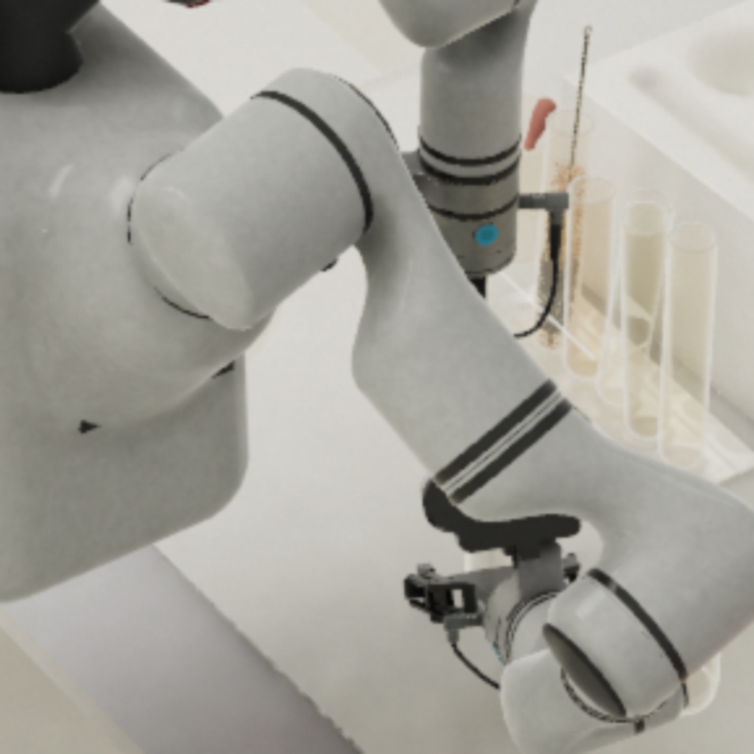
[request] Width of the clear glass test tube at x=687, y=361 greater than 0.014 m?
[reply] yes
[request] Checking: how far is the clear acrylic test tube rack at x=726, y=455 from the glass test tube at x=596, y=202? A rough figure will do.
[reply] 0.2 m
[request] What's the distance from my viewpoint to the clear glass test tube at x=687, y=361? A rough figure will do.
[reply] 2.3 m
